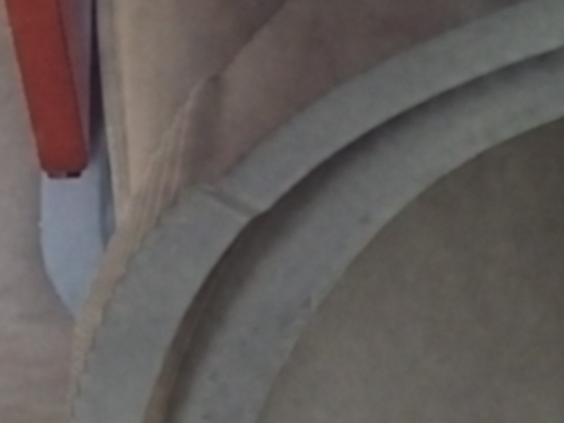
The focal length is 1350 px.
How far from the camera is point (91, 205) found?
0.661 feet

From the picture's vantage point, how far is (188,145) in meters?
0.11

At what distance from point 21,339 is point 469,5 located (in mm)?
135

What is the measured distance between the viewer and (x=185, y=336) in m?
0.12

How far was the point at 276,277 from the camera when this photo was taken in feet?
0.34

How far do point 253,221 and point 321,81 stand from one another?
1.7 centimetres

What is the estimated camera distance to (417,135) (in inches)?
3.91

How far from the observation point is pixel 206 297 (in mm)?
116

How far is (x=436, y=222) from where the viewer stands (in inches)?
6.74

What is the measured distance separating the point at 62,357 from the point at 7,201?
0.090ft

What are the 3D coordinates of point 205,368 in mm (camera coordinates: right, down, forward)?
(-6, 13, 110)

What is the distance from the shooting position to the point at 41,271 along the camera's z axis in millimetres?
214

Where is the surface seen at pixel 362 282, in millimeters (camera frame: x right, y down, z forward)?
(10, 9, 169)

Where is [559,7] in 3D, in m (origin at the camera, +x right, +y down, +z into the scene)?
(0.018, -0.013, 0.090)

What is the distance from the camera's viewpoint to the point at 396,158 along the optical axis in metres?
0.10
